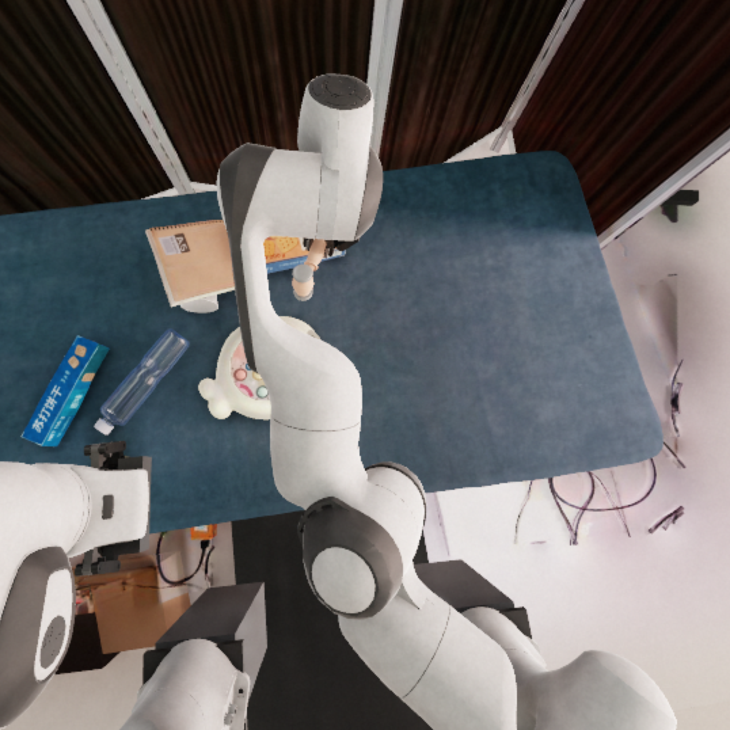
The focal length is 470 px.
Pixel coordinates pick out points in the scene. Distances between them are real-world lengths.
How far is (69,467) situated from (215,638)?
57.2 centimetres

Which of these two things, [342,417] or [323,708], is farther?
[323,708]

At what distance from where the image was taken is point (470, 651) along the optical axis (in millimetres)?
557

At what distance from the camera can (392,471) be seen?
626 millimetres

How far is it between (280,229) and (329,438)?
239 mm

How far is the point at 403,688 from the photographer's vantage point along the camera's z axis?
552 mm

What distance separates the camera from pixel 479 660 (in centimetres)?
55.5

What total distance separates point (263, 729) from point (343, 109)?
153.4cm

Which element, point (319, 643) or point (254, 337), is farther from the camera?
point (319, 643)

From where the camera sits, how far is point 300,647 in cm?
139.5

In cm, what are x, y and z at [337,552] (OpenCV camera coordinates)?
(-3.1, 18.0, 48.8)

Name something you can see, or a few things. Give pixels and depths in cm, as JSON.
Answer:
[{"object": "clear plastic bottle", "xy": [158, 369], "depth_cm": 89.9}, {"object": "blue cookie box", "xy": [45, 428], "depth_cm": 87.0}]

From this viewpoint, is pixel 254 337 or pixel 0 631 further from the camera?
pixel 254 337

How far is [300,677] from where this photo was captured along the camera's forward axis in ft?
4.54

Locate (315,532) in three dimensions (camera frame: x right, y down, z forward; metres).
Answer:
(-0.055, 0.168, 0.507)

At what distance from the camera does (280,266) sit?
967 mm

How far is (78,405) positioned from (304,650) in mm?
939

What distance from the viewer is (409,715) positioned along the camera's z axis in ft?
4.56
